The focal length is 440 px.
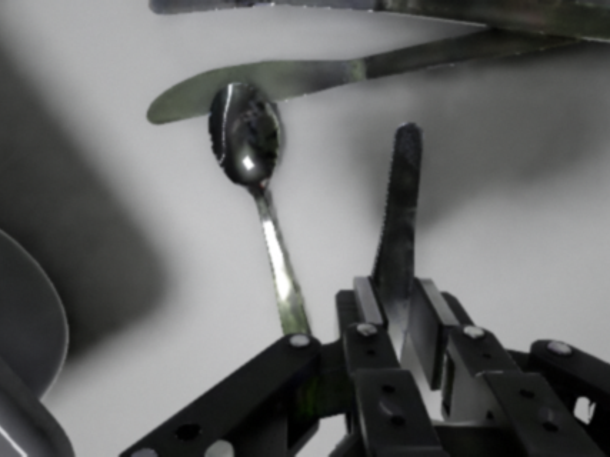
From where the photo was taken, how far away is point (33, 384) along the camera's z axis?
0.605 ft

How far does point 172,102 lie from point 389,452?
17.4cm

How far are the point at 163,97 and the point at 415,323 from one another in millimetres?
144

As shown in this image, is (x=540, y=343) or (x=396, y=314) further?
(x=396, y=314)

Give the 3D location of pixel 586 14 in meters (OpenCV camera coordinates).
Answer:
(0.104, -0.079, 0.170)

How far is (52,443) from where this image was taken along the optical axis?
0.144 metres

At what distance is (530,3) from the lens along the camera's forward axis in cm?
17.0

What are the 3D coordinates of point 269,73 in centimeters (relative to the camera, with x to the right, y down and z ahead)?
(-1.5, -6.7, 19.0)

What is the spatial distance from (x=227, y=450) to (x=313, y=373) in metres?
0.035

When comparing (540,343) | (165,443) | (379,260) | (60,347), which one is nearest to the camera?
(165,443)

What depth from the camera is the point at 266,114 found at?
7.53 inches

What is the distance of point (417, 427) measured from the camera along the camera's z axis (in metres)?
0.079

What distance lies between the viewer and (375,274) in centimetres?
15.9

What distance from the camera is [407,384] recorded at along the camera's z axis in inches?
3.55

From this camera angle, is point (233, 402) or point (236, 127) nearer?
point (233, 402)

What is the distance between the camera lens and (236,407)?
0.090m

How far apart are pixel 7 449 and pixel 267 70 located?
168mm
